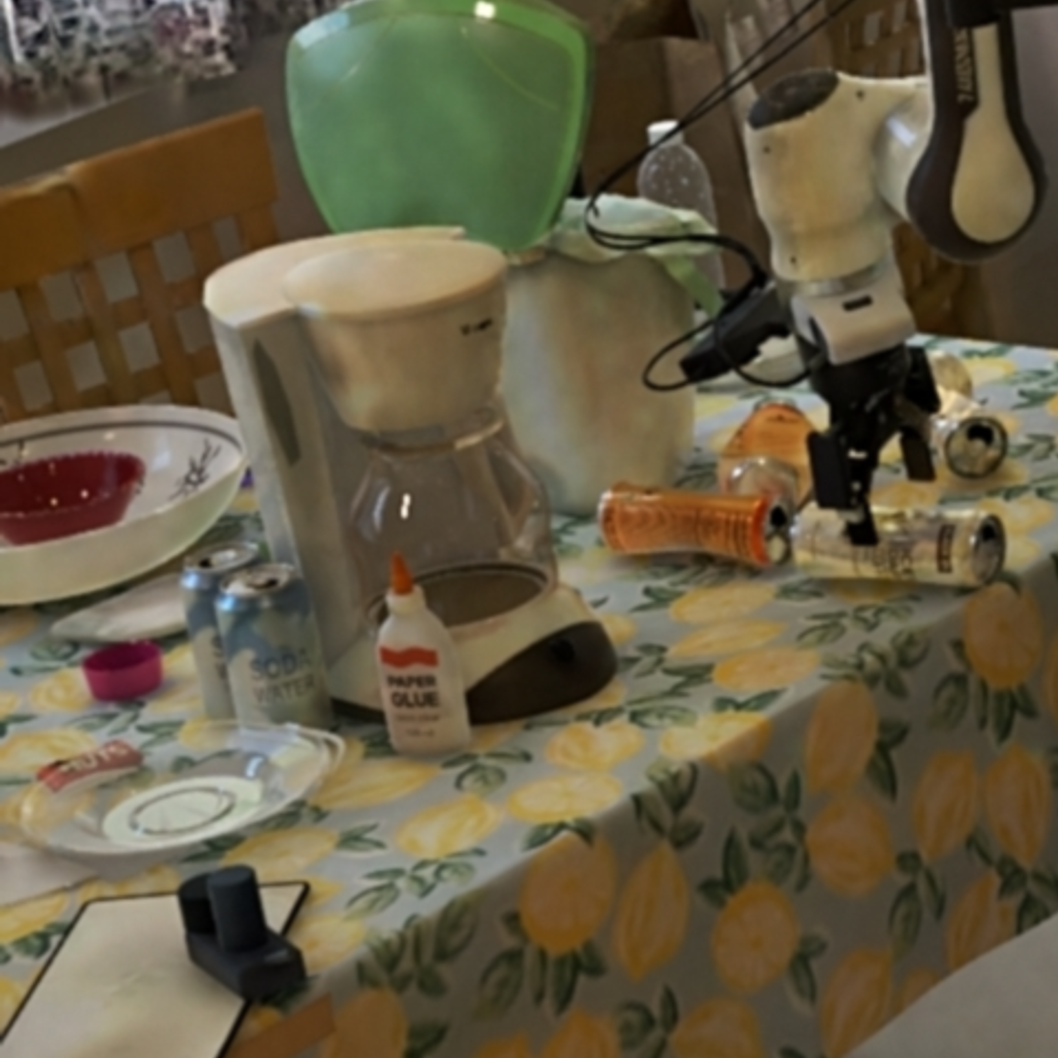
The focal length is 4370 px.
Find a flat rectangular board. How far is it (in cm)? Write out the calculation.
Location: (122, 1003)
Edge pixels: (17, 1009), (229, 991)
Size in the image = sqrt((229 - 17)^2 + (1009 - 991)^2) = 213 px
Physical size ≈ 13.6 cm
Distance from the camera = focal length * physical size / size in the image = 4370 * 13.6 / 213 = 279.0 cm
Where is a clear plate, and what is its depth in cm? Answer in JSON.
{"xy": [250, 770], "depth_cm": 303.8}
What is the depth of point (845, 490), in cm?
313.4
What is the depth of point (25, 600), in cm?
340.2
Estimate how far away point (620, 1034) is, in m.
2.930
